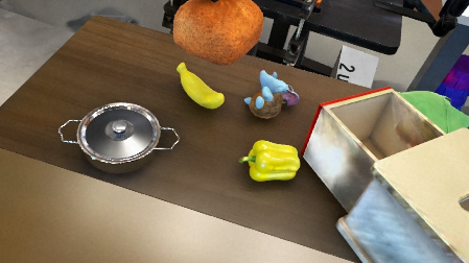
Query: How far off is the banana from whoever took this picture?
A: 218.3 cm
B: 85.1 cm
C: 53.1 cm
D: 136.3 cm
Result: C: 53.1 cm
Query: How long would the yellow bell pepper be if I held it up to a ruler?
A: 13.0 cm
B: 7.4 cm
Result: B: 7.4 cm
Query: For a 3 cm opening, is the yellow bell pepper narrow enough?
A: Yes
B: No
Result: B: No
